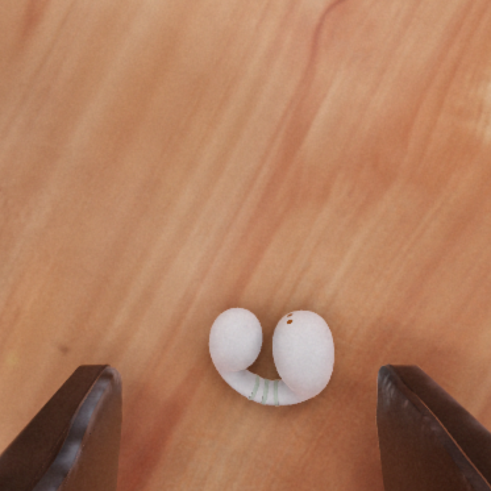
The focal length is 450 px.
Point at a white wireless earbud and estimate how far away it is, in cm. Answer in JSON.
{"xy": [242, 345], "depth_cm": 9.4}
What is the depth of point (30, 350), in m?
0.11
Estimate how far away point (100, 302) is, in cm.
10.7
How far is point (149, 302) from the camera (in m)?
0.11
